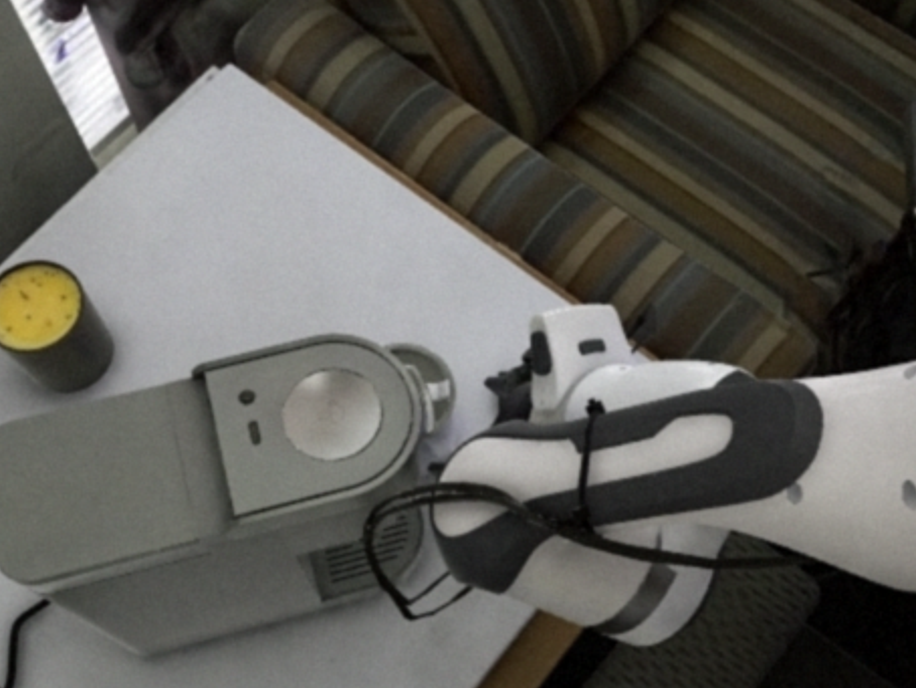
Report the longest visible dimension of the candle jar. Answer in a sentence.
Measured along its longest side, the candle jar is about 129 mm.
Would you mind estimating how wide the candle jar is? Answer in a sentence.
Width-wise, the candle jar comes in at 87 mm.
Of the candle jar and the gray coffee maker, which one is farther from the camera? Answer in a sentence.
Measured from the camera, the farther of the gray coffee maker and the candle jar is the candle jar.
